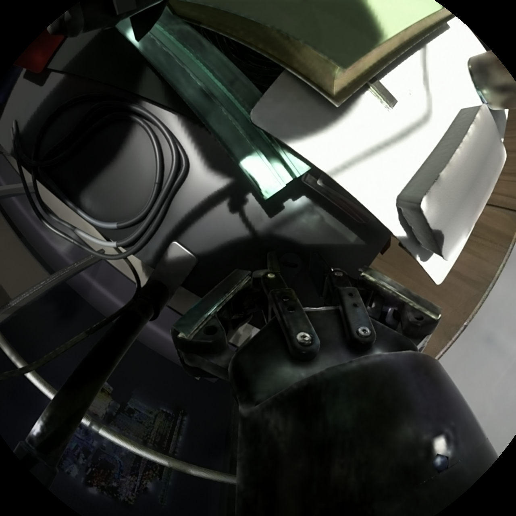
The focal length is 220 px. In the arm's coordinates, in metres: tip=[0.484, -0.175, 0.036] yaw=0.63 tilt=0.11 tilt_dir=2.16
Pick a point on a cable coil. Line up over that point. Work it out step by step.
Cable coil: at (124, 103)
Where the gripper would land: (290, 257)
Error right in the image ≈ -0.142 m
Error up in the image ≈ 0.145 m
Image right, in the arm's axes = (cos(yaw), sin(yaw)) = (cos(0.63), sin(0.63)) = (0.808, 0.589)
Image up, in the arm's axes = (-sin(yaw), cos(yaw)) = (-0.589, 0.808)
Move = error right × image right + error up × image up = -0.142 × (0.808, 0.589) + 0.145 × (-0.589, 0.808) = (-0.200, 0.034) m
Target = tip + move = (0.484, -0.175) + (-0.200, 0.034) = (0.284, -0.141) m
Length of the move = √((-0.200)² + 0.034²) = 0.203 m
Lined up already (within 0.02 m)? 0.203 ≥ 0.02, so no
